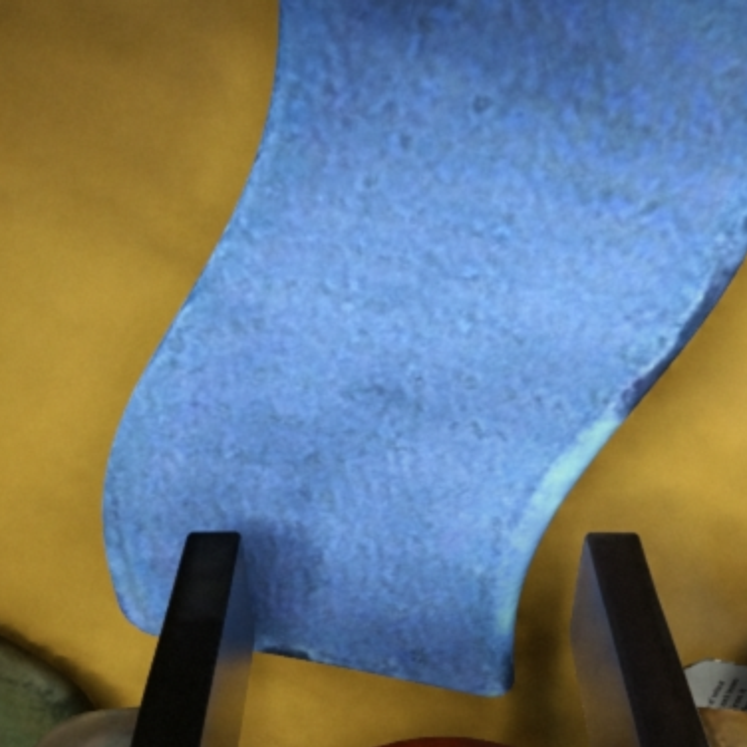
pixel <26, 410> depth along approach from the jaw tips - 0.026 m.
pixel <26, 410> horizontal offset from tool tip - 0.062 m left.
